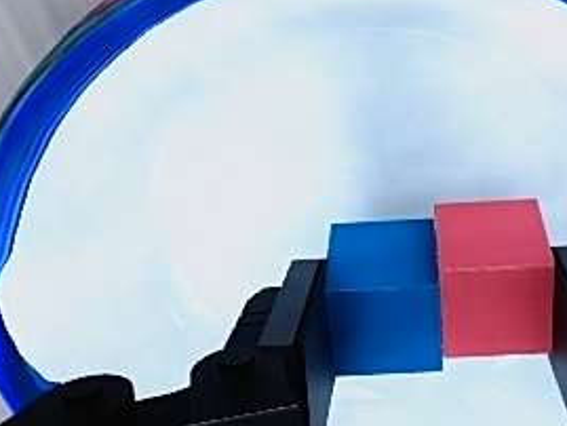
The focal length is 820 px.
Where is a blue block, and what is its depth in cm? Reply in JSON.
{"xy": [376, 287], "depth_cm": 14.1}
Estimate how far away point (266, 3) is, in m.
0.134
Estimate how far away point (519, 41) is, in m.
0.151
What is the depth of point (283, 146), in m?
0.166
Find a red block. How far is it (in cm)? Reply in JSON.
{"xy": [492, 298], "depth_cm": 14.1}
